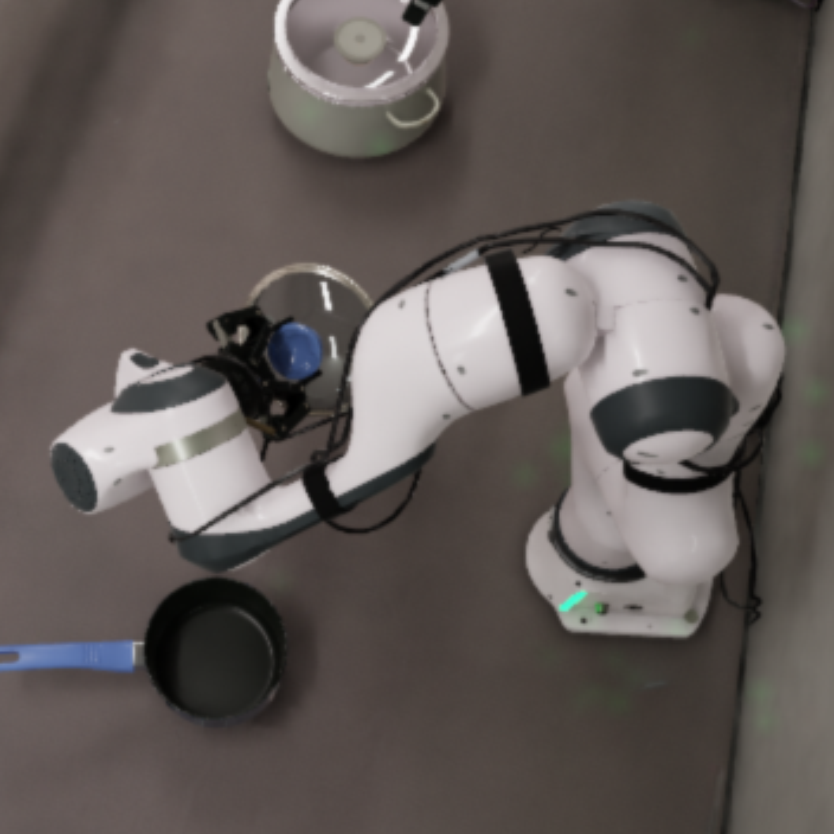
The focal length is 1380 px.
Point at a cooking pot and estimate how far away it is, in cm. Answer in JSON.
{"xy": [344, 119], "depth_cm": 188.1}
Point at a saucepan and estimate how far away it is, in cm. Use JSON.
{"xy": [214, 676], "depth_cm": 166.5}
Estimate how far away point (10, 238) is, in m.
1.936
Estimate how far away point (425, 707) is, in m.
1.646
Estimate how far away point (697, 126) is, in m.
1.983
